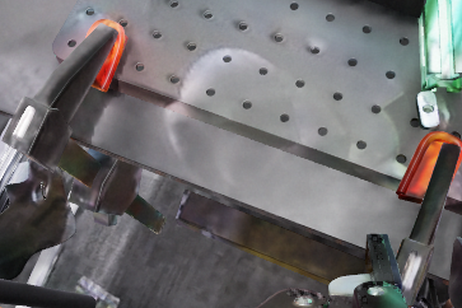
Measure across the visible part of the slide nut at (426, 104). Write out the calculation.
True size ≈ 2.5 cm
Edges: (424, 91), (430, 129)
Size in the image = √((430 − 424)² + (129 − 91)²) = 38 px
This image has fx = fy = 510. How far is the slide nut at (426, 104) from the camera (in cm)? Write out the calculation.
Depth = focal length × true size / size in the image = 510 × 2.5 / 38 = 33.6 cm
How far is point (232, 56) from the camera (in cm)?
33.4
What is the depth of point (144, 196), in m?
1.216
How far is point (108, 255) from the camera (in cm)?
118.5
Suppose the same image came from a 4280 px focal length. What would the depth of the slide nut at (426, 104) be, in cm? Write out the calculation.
Depth = focal length × true size / size in the image = 4280 × 2.5 / 38 = 281.6 cm
